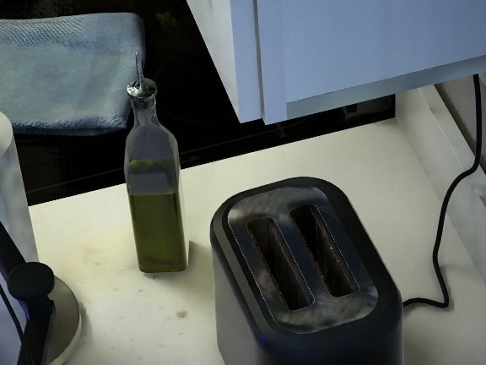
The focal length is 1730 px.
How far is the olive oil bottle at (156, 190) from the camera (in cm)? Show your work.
Physical size ~ 6.4 cm
Opposite edges: (127, 194), (182, 187)
Size in pixels = sqrt((182 - 127)**2 + (194 - 187)**2) = 55 px
Depth = focal length * physical size / size in pixels = 1730 * 6.4 / 55 = 201.3 cm
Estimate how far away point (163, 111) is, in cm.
217.5
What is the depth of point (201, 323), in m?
1.919
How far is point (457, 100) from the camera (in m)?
1.977
